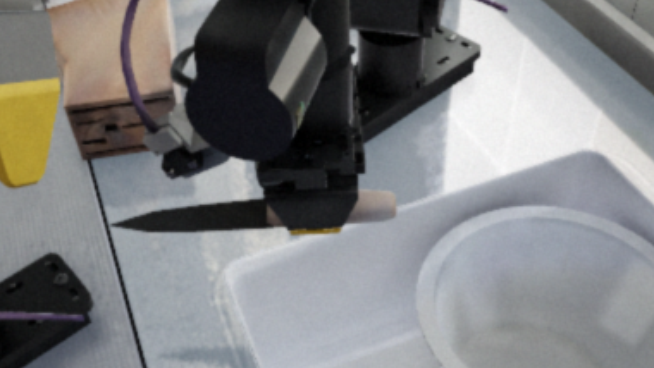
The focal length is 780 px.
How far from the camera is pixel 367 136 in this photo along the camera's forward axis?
0.751m

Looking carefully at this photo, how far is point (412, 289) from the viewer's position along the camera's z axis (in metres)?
0.776

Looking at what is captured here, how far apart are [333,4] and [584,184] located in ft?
1.411

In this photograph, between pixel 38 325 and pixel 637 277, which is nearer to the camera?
pixel 38 325

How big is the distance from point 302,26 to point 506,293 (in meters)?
0.465

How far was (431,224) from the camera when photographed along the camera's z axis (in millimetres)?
721

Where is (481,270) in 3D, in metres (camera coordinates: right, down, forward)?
(0.141, 0.081, 0.745)

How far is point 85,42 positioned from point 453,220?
0.405 metres

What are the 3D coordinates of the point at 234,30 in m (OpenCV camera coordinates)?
(-0.042, -0.071, 0.353)

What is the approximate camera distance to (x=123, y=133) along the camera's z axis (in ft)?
2.413

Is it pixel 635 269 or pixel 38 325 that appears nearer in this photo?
pixel 38 325

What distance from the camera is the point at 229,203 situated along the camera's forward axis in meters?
0.570

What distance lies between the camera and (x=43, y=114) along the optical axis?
27.3 centimetres

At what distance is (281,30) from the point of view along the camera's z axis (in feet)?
1.182

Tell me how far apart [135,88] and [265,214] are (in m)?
0.145

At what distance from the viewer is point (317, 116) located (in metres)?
0.463

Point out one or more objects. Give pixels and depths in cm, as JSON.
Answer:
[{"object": "small black knife", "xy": [257, 219], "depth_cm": 56.1}, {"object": "plastic container", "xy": [536, 351], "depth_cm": 78.1}]
